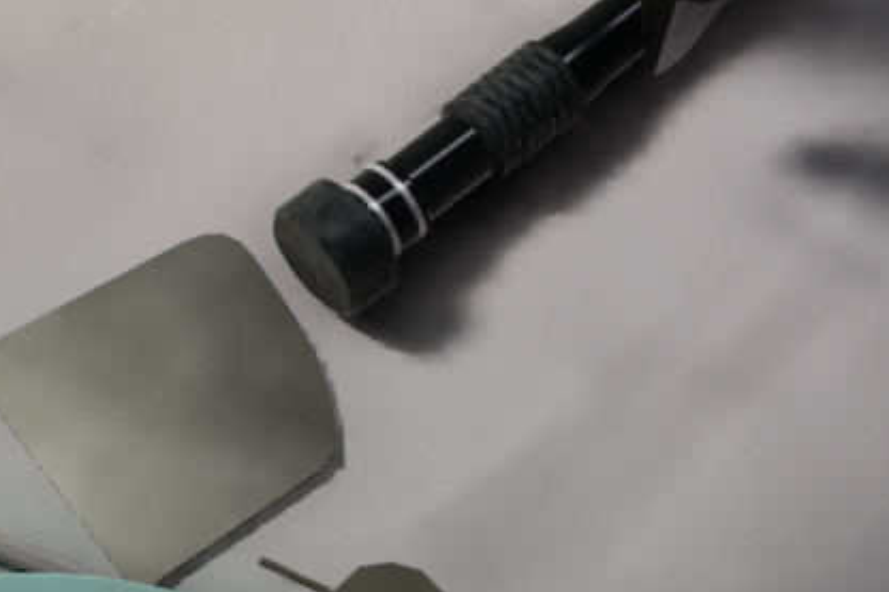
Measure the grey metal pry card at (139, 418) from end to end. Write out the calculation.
True size: about 3.9 cm
Opposite edges: (49, 480), (293, 314)
Apparent size = sqrt((293 - 49)^2 + (480 - 314)^2) = 295 px
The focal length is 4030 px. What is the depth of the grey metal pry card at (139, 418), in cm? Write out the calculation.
Depth = focal length * true size / apparent size = 4030 * 3.9 / 295 = 53.3 cm
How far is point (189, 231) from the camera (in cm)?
53.5
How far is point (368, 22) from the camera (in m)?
0.552
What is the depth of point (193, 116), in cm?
54.4
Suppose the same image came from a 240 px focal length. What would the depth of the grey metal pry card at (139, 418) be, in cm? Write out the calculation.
Depth = focal length * true size / apparent size = 240 * 3.9 / 295 = 3.2 cm
